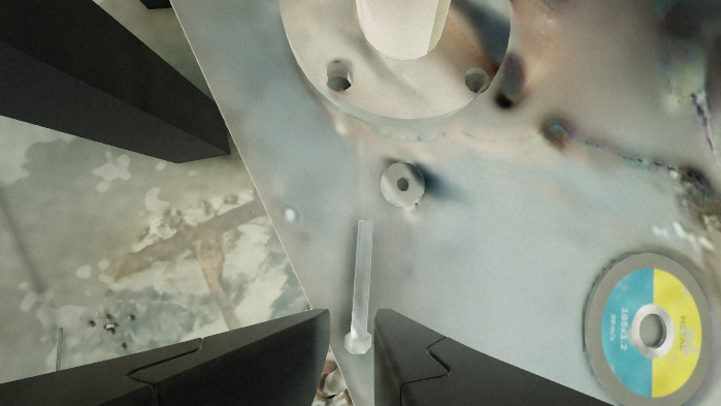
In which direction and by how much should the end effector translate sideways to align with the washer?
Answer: right: 0.013 meters
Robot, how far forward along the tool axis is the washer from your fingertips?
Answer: 0.034 meters
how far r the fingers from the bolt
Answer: 0.029 meters
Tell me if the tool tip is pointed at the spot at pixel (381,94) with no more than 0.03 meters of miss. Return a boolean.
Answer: false
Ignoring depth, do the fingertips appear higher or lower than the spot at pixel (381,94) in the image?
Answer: lower
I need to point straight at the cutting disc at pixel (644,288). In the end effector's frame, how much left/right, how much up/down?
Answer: right: 0.131 meters, then down: 0.013 meters
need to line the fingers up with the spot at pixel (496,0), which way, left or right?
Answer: right
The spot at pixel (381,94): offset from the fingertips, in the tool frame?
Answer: right: 0.007 meters, then up: 0.073 meters, then forward: 0.032 meters
